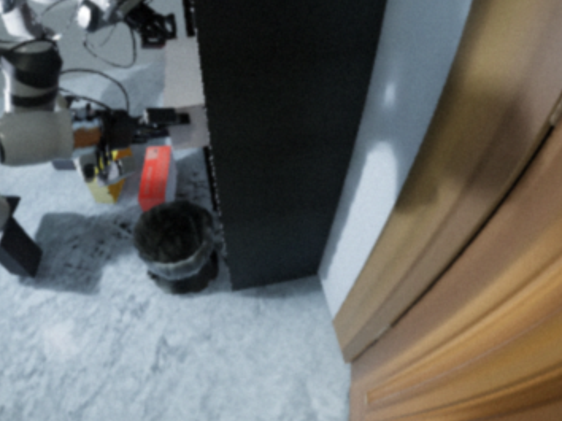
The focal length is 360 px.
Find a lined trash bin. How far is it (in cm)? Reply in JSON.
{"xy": [177, 223], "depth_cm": 130.3}
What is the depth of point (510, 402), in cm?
28.7
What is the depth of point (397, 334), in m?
0.712
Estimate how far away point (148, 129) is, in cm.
62.7
